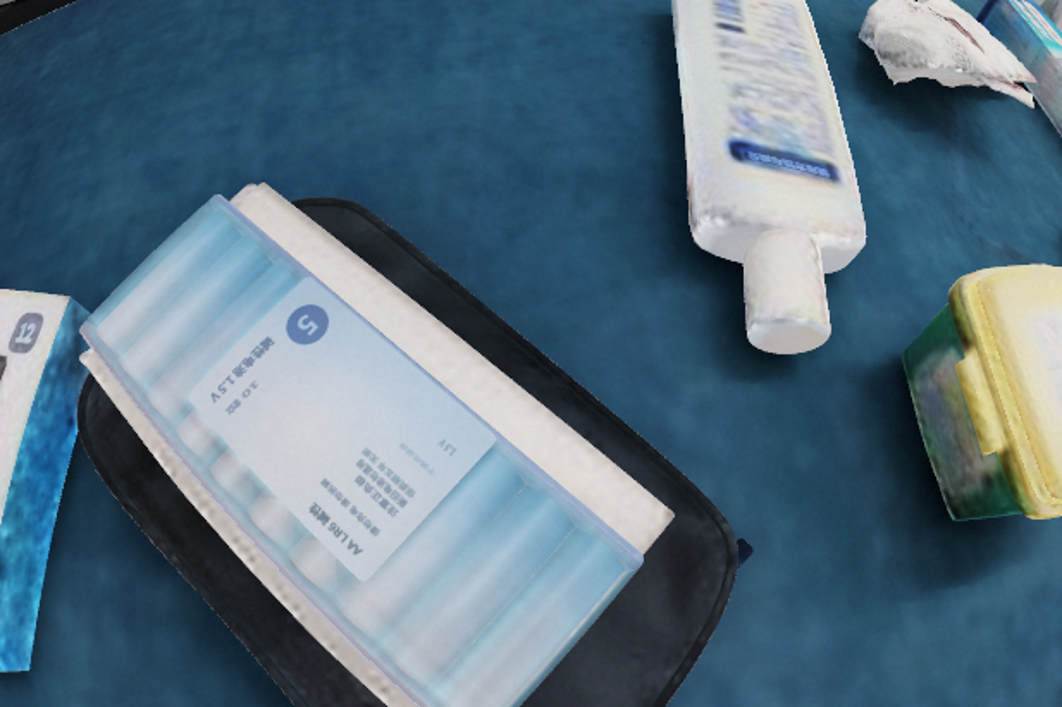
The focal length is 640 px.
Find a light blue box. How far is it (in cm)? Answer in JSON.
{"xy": [360, 422], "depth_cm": 13.3}
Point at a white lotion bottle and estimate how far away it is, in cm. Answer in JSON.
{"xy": [765, 107], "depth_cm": 22.2}
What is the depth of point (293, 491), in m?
0.13
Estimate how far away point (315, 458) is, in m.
0.13
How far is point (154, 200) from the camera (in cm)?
24.8
